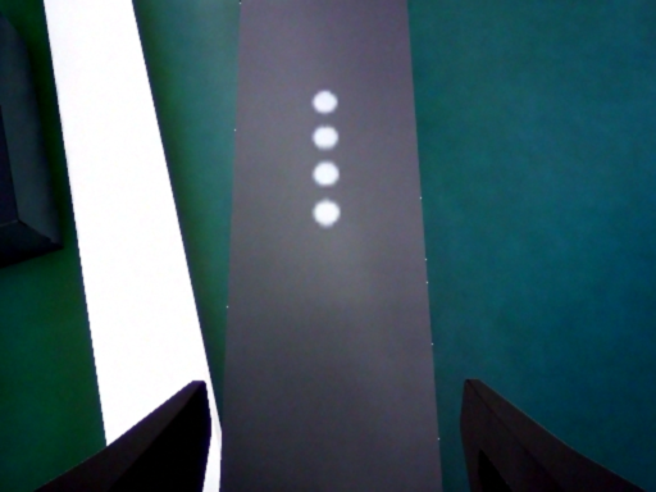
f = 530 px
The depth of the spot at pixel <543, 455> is 7.7 centimeters.
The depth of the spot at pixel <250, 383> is 8.8 centimeters.
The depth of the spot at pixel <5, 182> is 19.0 centimeters.
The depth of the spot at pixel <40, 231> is 19.9 centimeters.
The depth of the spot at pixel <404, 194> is 9.7 centimeters.
